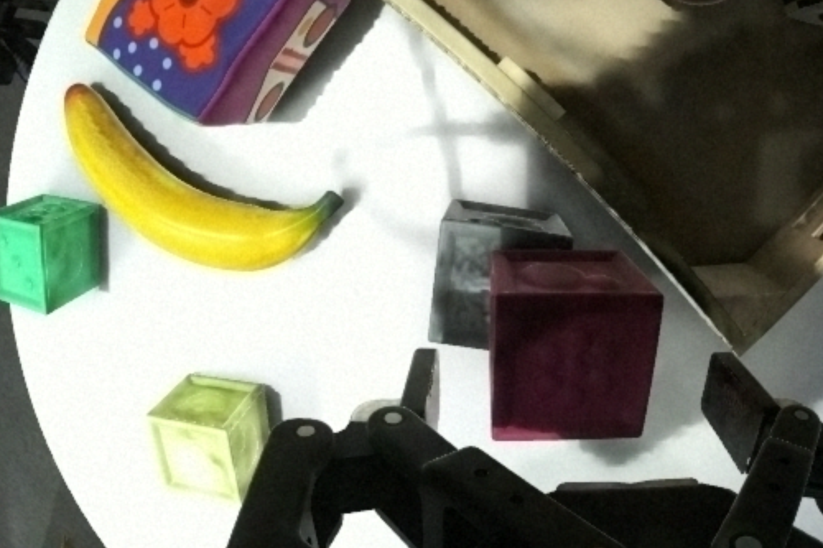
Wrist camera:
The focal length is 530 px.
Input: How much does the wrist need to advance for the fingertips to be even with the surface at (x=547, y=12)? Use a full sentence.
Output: Along the tool axis, the surface at (x=547, y=12) sits beyond the tool tip by 10.0 centimetres.
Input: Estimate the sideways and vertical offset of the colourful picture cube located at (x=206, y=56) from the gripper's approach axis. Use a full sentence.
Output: Aligning the claw with the colourful picture cube located at (x=206, y=56) in gripper coordinates takes 13.2 centimetres to the left and 10.3 centimetres up.
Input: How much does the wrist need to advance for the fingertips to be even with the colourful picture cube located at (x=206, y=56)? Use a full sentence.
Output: Along the tool axis, the colourful picture cube located at (x=206, y=56) sits beyond the tool tip by 3.0 centimetres.
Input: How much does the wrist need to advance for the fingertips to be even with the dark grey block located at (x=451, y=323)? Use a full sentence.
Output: Along the tool axis, the dark grey block located at (x=451, y=323) sits beyond the tool tip by 5.3 centimetres.
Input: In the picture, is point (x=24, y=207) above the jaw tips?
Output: Yes.
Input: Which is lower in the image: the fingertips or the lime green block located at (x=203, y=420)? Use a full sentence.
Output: In the image, the lime green block located at (x=203, y=420) appears lower than the fingertips.
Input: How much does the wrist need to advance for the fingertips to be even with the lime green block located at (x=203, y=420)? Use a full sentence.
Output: Along the tool axis, the lime green block located at (x=203, y=420) sits beyond the tool tip by 6.2 centimetres.
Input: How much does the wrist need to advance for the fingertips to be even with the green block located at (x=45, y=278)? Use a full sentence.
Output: Along the tool axis, the green block located at (x=45, y=278) sits beyond the tool tip by 5.7 centimetres.
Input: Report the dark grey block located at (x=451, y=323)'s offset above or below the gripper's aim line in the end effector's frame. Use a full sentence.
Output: The gripper's vertical error to the dark grey block located at (x=451, y=323), expressed in its own frame, is 1.1 centimetres down.
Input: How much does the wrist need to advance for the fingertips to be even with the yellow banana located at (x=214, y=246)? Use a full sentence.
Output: Along the tool axis, the yellow banana located at (x=214, y=246) sits beyond the tool tip by 7.2 centimetres.
